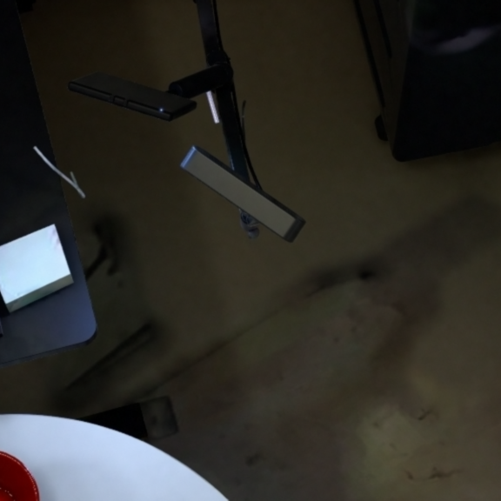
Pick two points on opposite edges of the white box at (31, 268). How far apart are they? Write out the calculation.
True span: about 9.2 cm
Edge pixels: (19, 238), (43, 296)
Apparent span = sqrt((43 - 19)^2 + (296 - 238)^2) = 63 px
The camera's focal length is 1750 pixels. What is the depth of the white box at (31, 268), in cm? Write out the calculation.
Depth = focal length * true span / apparent span = 1750 * 9.2 / 63 = 255.6 cm
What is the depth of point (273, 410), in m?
3.389
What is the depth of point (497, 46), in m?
3.115
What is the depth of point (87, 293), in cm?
256.5
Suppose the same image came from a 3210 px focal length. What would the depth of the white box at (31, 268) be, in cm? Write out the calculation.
Depth = focal length * true span / apparent span = 3210 * 9.2 / 63 = 468.8 cm
